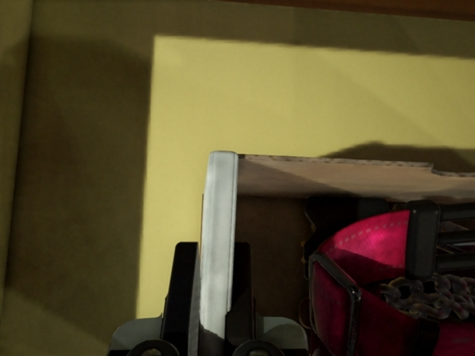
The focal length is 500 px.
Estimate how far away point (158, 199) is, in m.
0.204
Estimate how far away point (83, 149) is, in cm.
20.4
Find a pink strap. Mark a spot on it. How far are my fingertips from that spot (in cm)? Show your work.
Where the fingertips would meet: at (215, 268), depth ≈ 15.0 cm
Pink strap: at (360, 249), depth ≈ 17.4 cm
Ahead = object depth − fingertip depth = 17.4 − 15.0 = 2.4 cm
Right of the fingertips ≈ 5.0 cm
Down from the fingertips ≈ -0.2 cm
Distance = √(ahead² + right² + down²) = √(2.4² + 5.0² + (-0.2)²) = 5.5 cm
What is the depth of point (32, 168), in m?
0.201
